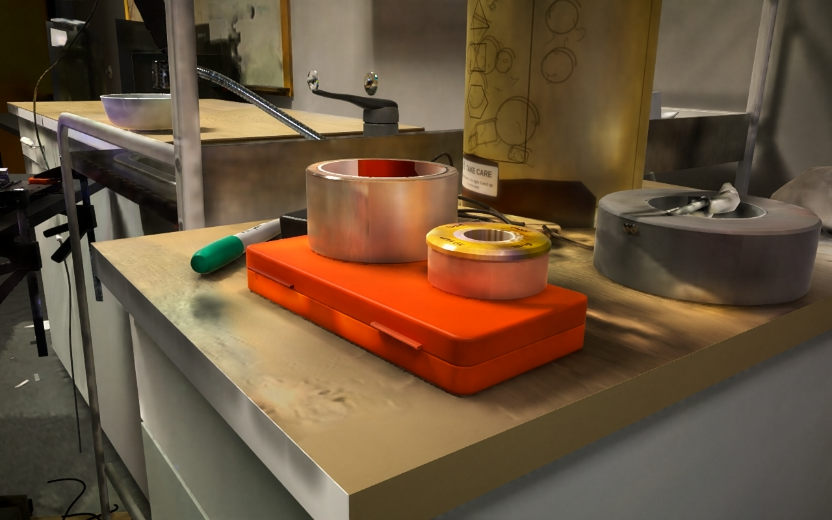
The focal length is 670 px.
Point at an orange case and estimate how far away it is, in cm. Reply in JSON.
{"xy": [465, 356], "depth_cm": 29.2}
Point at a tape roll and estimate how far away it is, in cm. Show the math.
Location: (517, 270)
Endpoints: (427, 261), (548, 261)
Size in the image = 548 - 427 = 121 px
Real size ≈ 6.2 cm
Distance from the camera = focal length · real size / size in the image = 670 · 6.2 / 121 = 34.3 cm
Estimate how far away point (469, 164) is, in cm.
65.0
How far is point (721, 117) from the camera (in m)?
1.239
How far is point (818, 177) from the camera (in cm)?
59.8
